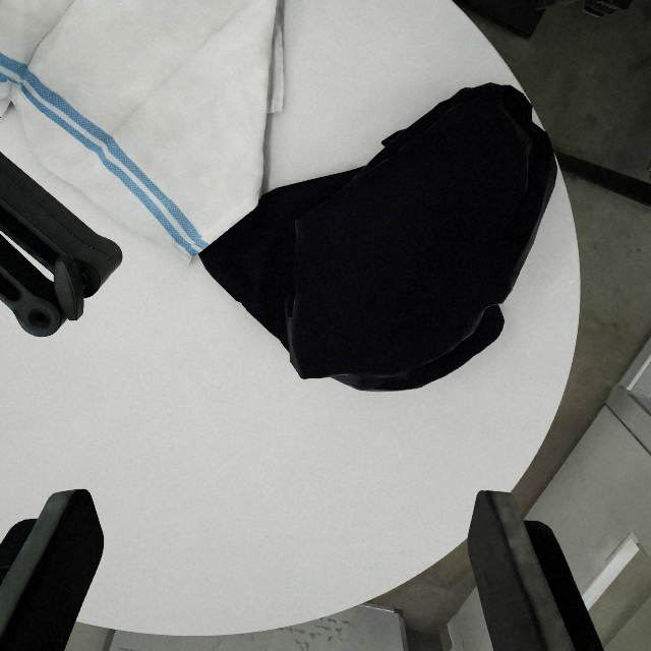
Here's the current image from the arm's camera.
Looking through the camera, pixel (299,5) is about 47.7 cm away.
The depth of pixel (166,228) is 52.5 cm.
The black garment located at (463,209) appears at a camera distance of 47.7 cm.
